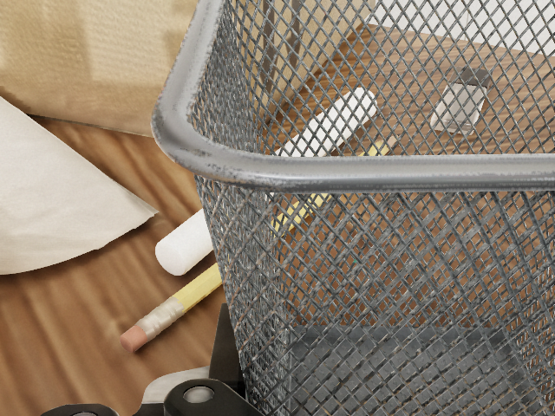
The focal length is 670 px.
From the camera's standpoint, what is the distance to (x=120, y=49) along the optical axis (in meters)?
0.30

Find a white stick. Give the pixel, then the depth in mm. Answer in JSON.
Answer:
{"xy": [199, 243], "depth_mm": 233}

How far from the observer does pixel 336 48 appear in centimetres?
16.2

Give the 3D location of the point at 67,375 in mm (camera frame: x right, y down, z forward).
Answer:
(-63, 50, 199)

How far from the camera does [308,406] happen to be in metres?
0.18

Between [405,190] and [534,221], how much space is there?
0.062 ft

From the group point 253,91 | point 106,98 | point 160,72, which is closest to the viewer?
point 253,91

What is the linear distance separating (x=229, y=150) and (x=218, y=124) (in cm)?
4.0

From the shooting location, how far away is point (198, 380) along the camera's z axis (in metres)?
0.12

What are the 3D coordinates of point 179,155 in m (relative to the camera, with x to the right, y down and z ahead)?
(-0.012, -0.006, 0.078)

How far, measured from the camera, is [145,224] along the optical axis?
26.3cm

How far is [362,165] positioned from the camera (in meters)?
0.07

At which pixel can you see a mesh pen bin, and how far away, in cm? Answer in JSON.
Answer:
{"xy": [401, 360], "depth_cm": 19.2}

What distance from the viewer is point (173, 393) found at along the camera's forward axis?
111mm

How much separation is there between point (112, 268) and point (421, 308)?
0.554ft

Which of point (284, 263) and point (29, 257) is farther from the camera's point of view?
point (29, 257)

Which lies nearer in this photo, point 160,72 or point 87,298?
point 87,298

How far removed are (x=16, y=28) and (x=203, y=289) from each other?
0.565ft

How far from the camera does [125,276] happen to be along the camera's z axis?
0.24 meters
